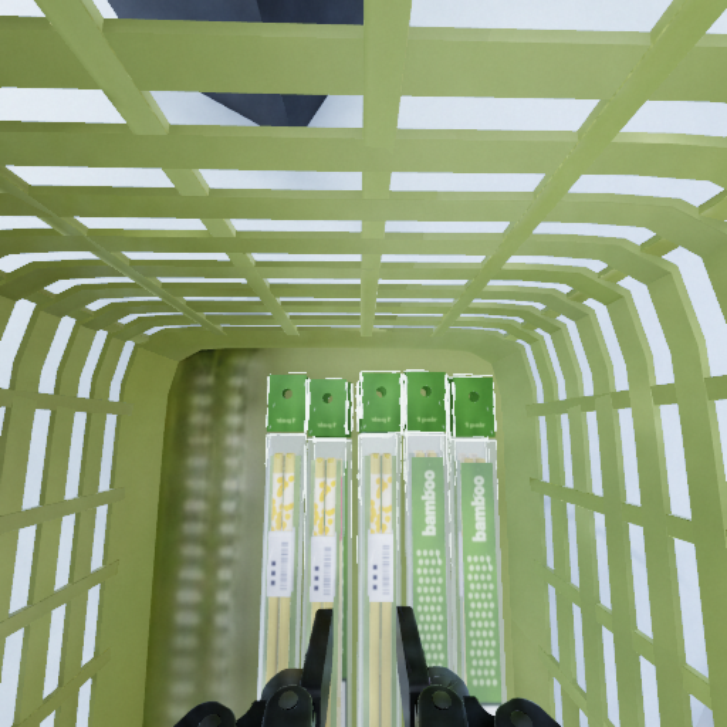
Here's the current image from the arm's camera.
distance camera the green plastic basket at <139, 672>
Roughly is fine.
The camera is 7 inches from the green plastic basket at <139, 672>.
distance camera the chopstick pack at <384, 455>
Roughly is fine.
The camera is 8 inches from the chopstick pack at <384, 455>.
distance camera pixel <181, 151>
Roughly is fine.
The camera is 3 inches from pixel <181, 151>.
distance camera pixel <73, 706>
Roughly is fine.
The camera is 6 inches from pixel <73, 706>.
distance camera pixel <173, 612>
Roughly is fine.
The camera is 8 inches from pixel <173, 612>.
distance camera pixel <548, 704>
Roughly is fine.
The camera is 7 inches from pixel <548, 704>.
